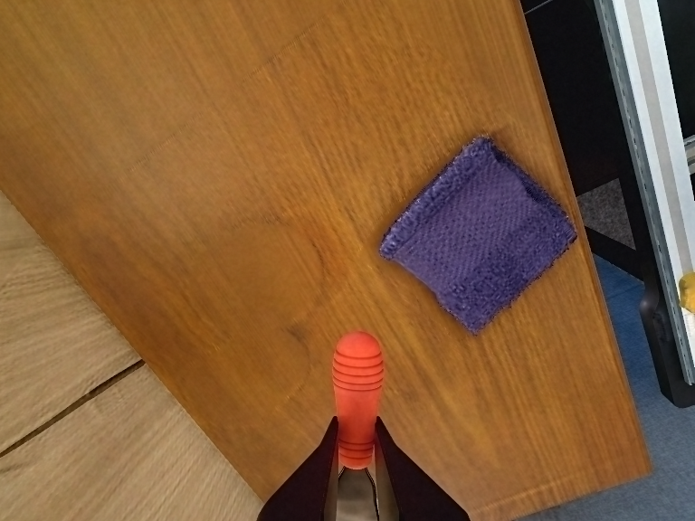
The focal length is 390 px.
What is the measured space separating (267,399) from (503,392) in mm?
200

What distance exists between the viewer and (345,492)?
200 mm

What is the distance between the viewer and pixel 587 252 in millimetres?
283

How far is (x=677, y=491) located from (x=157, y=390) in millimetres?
508

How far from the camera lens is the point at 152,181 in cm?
25.9

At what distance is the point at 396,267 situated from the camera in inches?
11.19

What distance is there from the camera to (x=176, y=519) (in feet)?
0.908

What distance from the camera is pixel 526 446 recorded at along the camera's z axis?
0.350m

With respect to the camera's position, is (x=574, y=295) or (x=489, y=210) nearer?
(x=489, y=210)

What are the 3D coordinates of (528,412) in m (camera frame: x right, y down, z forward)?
(0.157, 0.133, 0.336)

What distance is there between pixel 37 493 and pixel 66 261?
149mm

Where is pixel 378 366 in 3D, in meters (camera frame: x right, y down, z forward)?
(0.013, 0.045, 0.164)

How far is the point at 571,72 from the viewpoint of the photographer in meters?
0.573

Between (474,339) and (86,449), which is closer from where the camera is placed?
(86,449)

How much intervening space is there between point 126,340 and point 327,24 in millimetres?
272

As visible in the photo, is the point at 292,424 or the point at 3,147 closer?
the point at 3,147

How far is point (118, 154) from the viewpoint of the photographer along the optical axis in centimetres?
25.2

